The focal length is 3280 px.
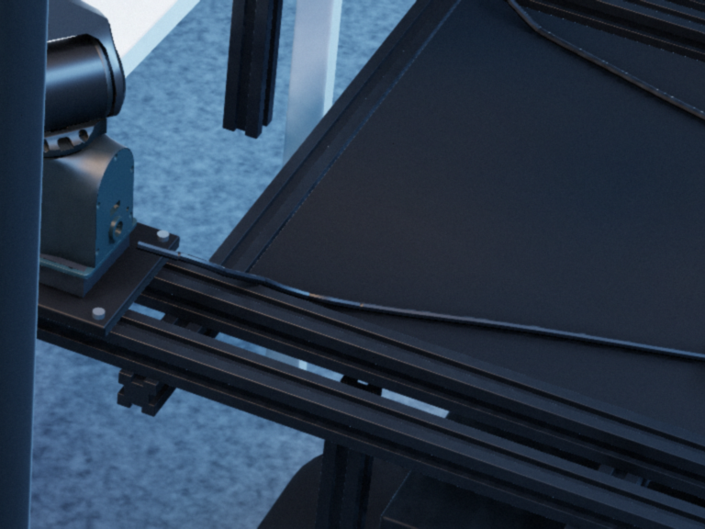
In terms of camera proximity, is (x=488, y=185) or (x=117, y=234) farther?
(x=488, y=185)

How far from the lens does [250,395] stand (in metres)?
2.310

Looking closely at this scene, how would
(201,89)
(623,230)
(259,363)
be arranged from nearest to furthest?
(259,363), (623,230), (201,89)

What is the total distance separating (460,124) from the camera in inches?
102.68

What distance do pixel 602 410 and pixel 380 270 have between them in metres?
0.233

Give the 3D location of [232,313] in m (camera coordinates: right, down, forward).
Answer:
(-0.086, 0.035, 2.367)

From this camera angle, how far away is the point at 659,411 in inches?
92.37

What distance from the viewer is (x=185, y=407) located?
3456 millimetres

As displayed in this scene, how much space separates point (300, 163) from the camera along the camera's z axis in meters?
2.557

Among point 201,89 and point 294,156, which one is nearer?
point 294,156

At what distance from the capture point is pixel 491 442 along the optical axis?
7.434 ft

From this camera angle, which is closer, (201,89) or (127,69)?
(127,69)

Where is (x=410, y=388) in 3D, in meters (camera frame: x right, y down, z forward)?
(0.042, 0.088, 2.337)

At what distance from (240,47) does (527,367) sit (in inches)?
14.19

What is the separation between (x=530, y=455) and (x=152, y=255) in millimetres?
324

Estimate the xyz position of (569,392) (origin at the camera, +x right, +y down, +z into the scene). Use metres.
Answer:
(0.153, 0.090, 2.316)

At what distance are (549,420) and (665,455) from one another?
8.6cm

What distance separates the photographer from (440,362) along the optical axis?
2.338 meters

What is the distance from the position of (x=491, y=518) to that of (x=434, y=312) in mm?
221

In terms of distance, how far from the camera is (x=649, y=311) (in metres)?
2.438

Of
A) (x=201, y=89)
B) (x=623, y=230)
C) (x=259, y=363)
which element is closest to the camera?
(x=259, y=363)

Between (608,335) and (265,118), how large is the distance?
353 millimetres

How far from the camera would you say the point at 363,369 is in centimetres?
234.7
